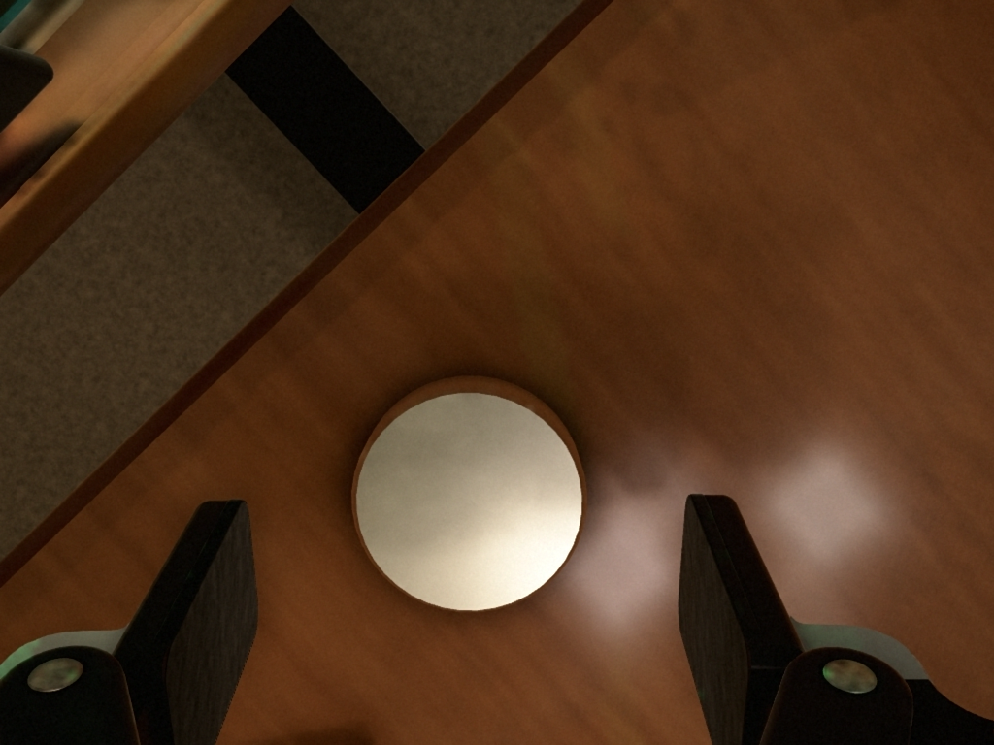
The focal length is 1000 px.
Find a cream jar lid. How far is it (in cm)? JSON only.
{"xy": [504, 504], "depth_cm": 16.0}
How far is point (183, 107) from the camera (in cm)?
21.4
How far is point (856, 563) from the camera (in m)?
0.173
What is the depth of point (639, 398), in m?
0.168
